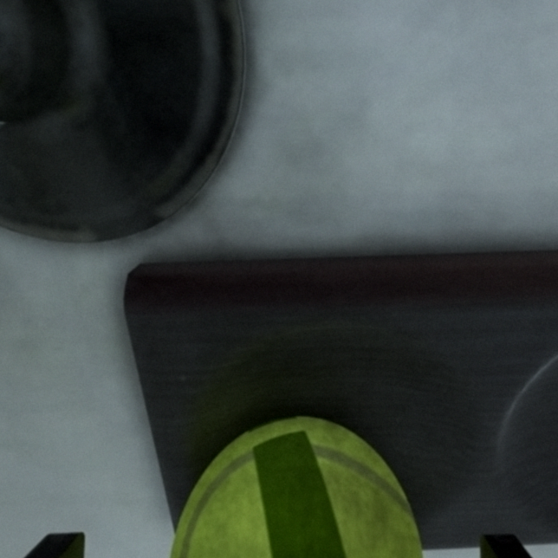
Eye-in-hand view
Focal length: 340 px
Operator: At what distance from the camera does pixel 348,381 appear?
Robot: It's roughly 12 centimeters from the lens.
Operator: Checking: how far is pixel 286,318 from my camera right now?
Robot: About 9 centimeters.
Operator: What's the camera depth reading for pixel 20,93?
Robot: The camera is 6 centimeters from pixel 20,93.
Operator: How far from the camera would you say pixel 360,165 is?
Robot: Looks like 9 centimeters.
